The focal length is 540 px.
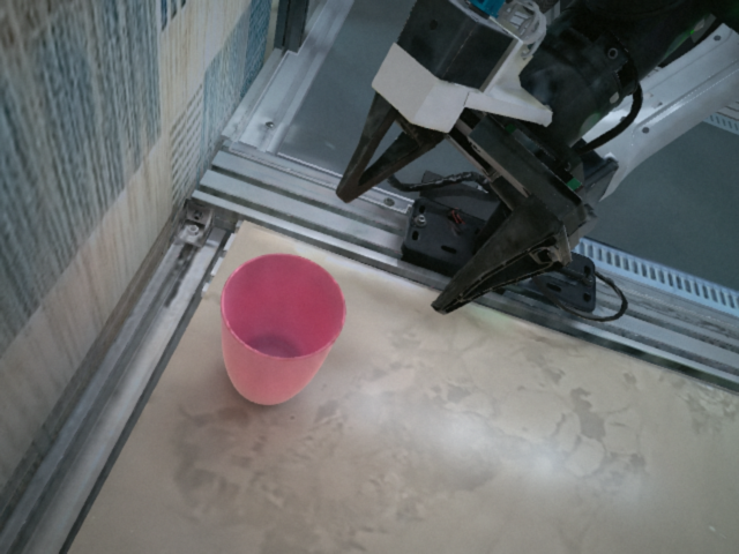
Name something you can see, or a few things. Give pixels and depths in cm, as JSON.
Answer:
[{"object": "opaque pink cup", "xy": [270, 300], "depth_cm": 40.4}]

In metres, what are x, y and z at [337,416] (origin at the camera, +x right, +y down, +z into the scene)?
(-0.025, 0.108, 0.420)

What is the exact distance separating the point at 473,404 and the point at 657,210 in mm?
402

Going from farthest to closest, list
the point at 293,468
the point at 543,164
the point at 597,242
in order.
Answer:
1. the point at 597,242
2. the point at 293,468
3. the point at 543,164

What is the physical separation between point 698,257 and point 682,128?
0.859 feet

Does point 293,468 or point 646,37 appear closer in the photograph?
point 646,37

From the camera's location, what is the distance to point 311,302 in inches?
15.59

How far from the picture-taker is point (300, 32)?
0.656 m

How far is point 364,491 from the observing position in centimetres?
39.3

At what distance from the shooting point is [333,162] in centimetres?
57.8

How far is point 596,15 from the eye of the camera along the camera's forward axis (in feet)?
0.879

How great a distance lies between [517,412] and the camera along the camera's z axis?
1.520 feet

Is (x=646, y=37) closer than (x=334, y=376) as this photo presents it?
Yes

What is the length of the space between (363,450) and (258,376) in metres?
0.114

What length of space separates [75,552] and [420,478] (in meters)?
0.233

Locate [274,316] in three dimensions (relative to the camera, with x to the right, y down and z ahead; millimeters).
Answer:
(-74, 31, 421)

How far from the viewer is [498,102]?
0.768ft

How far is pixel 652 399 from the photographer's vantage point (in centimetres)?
50.9
